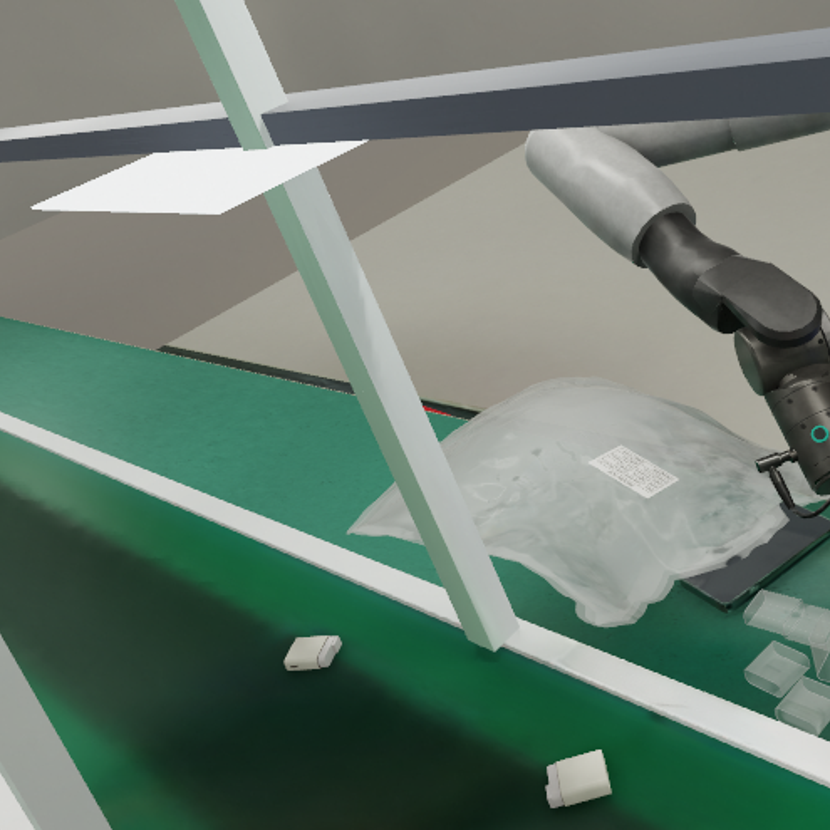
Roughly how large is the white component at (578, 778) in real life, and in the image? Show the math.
Real span ≈ 5.3 cm
Edges: (547, 788), (606, 771)
Span in pixels = √((606 - 547)² + (788 - 771)²) = 61 px
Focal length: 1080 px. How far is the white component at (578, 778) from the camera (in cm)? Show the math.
Depth = focal length · real span / span in pixels = 1080 · 5.3 / 61 = 93.8 cm
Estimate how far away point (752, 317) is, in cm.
86.3
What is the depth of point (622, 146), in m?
1.04
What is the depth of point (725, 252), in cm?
94.0
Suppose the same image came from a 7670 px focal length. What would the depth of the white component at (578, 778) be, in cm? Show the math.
Depth = focal length · real span / span in pixels = 7670 · 5.3 / 61 = 666.4 cm
